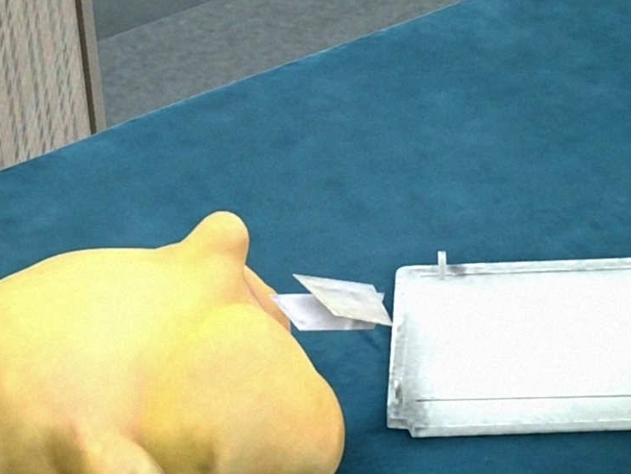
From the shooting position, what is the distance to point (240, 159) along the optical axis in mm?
1475

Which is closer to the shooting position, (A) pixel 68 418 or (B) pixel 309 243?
(A) pixel 68 418

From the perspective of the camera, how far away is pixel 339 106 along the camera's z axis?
1.50 m

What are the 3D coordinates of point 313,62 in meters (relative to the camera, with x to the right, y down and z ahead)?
(-0.001, -0.077, 1.529)

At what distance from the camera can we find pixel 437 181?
1454 mm

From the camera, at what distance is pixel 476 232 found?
142.5cm

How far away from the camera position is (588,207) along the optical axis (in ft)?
4.71

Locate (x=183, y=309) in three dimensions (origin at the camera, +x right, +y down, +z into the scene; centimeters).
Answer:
(-4.8, 2.6, 124.5)

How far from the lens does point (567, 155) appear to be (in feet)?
4.80

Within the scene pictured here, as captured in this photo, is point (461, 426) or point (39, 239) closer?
point (461, 426)

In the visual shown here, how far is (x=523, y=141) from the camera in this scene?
4.836 ft

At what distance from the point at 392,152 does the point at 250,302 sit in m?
0.22

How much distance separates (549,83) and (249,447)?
1.106 feet

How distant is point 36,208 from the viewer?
57.27 inches

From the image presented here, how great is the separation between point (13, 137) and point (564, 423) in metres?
0.72

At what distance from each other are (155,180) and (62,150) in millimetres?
48
